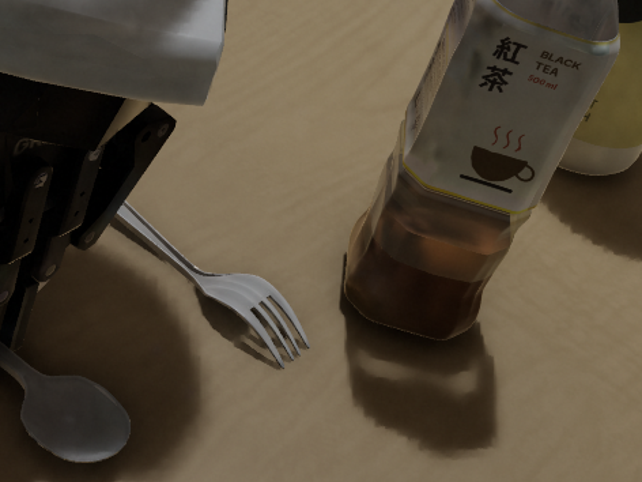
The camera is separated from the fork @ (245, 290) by 61.8cm.
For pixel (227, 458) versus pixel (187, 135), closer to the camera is pixel (227, 458).
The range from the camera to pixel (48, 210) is 51.8cm.
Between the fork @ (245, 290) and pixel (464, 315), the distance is 9.6cm.
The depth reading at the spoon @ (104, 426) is 54.7cm.
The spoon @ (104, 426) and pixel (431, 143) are 16.6cm apart.
